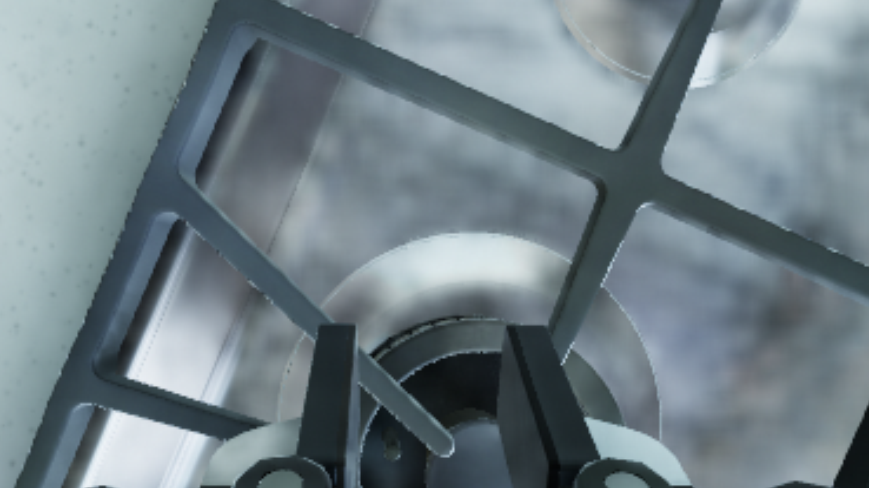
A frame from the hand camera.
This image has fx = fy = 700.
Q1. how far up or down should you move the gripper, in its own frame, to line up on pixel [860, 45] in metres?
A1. In tool coordinates, the vertical delta from the gripper's pointing axis to pixel [860, 45] is 0.027 meters up.

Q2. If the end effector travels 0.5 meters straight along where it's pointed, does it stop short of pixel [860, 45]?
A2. No.

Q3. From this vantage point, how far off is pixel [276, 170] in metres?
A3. Seen from the camera, pixel [276, 170] lies at a depth of 0.280 meters.

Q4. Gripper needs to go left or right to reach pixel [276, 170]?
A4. With the gripper as reference, pixel [276, 170] sits to the left.

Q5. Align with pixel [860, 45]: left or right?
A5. Compared with the jaws, pixel [860, 45] is off to the right.

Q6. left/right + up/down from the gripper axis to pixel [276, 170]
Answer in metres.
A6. In the end effector's frame, pointing the fingers straight at pixel [276, 170] calls for a shift of 0.054 meters left and 0.013 meters down.

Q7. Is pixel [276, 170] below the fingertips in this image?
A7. No.

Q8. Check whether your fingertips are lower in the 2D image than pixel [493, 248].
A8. Yes.

